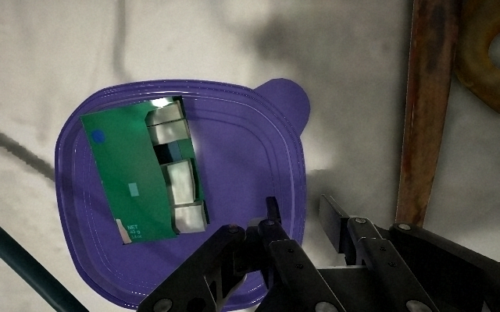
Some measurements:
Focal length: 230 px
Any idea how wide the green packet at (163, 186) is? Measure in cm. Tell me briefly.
Width-wise, the green packet at (163, 186) comes in at 6.1 cm.
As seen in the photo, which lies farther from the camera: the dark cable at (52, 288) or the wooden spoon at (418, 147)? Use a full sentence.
Of the two, the dark cable at (52, 288) and the wooden spoon at (418, 147), the farther is the wooden spoon.
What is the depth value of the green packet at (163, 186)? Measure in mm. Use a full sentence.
From the viewpoint of this photo, the green packet at (163, 186) is 144 mm away.
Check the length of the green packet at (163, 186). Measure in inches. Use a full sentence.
The overall length of the green packet at (163, 186) works out to 3.5 in.
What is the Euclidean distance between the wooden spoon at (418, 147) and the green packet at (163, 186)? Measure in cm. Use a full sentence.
Measured in 3D, the distance from the wooden spoon at (418, 147) to the green packet at (163, 186) is 16.2 cm.
